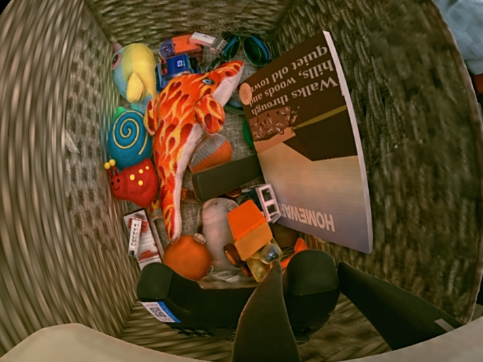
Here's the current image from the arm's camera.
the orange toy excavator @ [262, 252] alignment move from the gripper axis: 0.03 m left / 0.03 m down
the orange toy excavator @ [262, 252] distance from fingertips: 0.16 m
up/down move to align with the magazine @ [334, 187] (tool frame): 0.06 m up
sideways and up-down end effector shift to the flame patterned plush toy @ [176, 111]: 0.16 m left / 0.17 m up
